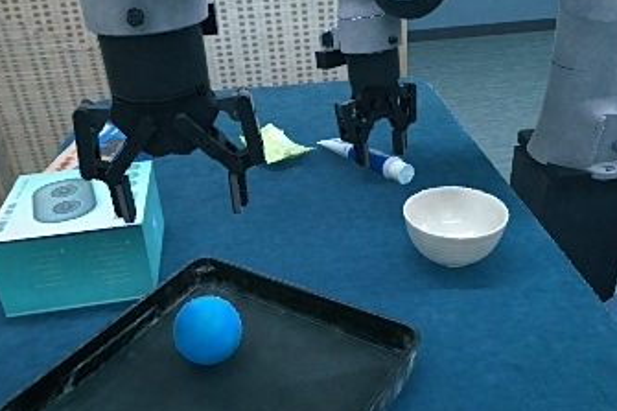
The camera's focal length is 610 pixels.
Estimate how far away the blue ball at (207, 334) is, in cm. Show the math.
True span ≈ 6.2 cm
Edges: (207, 297), (207, 364)
Apparent span = 364 - 297 = 67 px
Distance = focal length × true span / apparent span = 610 × 6.2 / 67 = 56.4 cm
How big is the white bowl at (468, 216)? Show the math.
True span ≈ 10.8 cm
Edges: (407, 226), (506, 226)
Apparent span = 506 - 407 = 99 px
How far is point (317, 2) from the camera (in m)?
1.364
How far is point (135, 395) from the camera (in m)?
0.569
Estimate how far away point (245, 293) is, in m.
0.689
